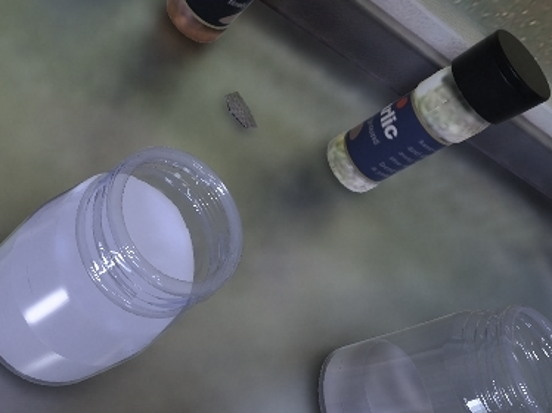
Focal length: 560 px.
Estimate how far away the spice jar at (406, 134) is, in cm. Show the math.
Actual size ≈ 8.5 cm
Endpoints: (338, 178), (464, 98)
Apparent size = √((464 - 338)² + (178 - 98)²) = 149 px
Depth = focal length × actual size / apparent size = 560 × 8.5 / 149 = 31.9 cm
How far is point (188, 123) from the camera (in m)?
0.29
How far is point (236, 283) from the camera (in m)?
0.26
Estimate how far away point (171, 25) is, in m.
0.32
